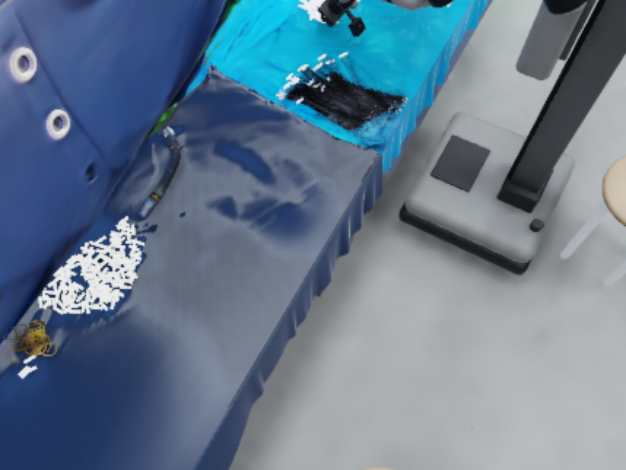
Prompt: The black cable at (x=156, y=199) is how far from the camera? Answer in metres. Return JSON.
Response: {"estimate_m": 1.74}

Prompt: Can you tell how far point (x=530, y=218) is from the camera? Answer in metres. Return JSON.
Response: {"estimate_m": 2.34}

Prompt: Would you say point (x=137, y=469) is behind point (x=369, y=186), depth-wise, from the camera's view? Return JSON.
Response: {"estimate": false}

Prompt: Please give distance of the black cable at (x=156, y=199) from point (x=137, y=469). Answer in metres. Return JSON.
Response: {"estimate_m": 0.69}

Prompt: What's the camera's distance to point (x=267, y=393)? Answer in metres. Return JSON.
Response: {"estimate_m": 2.27}

Prompt: If I drew a straight line from point (x=585, y=299) to point (x=369, y=186), how long would it be? Answer in metres. Return JSON.
Response: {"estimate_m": 1.07}

Prompt: For point (x=339, y=209) and point (x=448, y=285), which is farther from the camera? Return JSON.
Response: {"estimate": "point (x=448, y=285)"}

Prompt: what is distance of point (x=585, y=299) to the camera
Answer in metres. Return JSON.
Response: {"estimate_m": 2.43}

